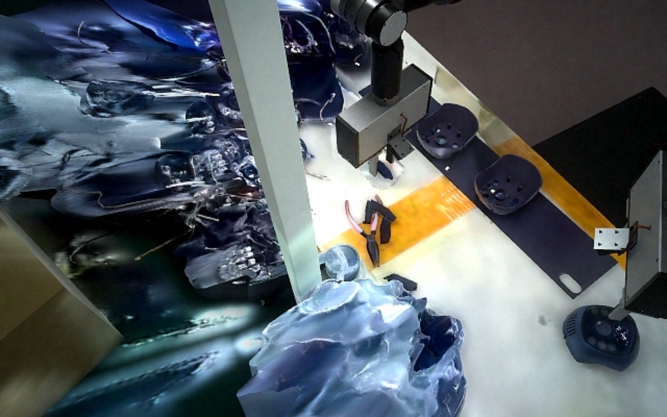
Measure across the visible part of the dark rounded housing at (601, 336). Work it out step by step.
True span ≈ 8.1 cm
Opposite edges: (595, 363), (608, 306)
Span in the image = √((608 - 595)² + (363 - 306)²) = 58 px
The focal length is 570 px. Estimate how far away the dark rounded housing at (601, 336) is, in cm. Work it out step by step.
Distance from the camera = focal length · true span / span in the image = 570 · 8.1 / 58 = 79.6 cm
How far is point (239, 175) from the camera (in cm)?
90.9
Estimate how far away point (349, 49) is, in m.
1.086
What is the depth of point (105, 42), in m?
1.037
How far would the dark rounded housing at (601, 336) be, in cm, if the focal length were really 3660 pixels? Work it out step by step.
Distance from the camera = focal length · true span / span in the image = 3660 · 8.1 / 58 = 511.1 cm
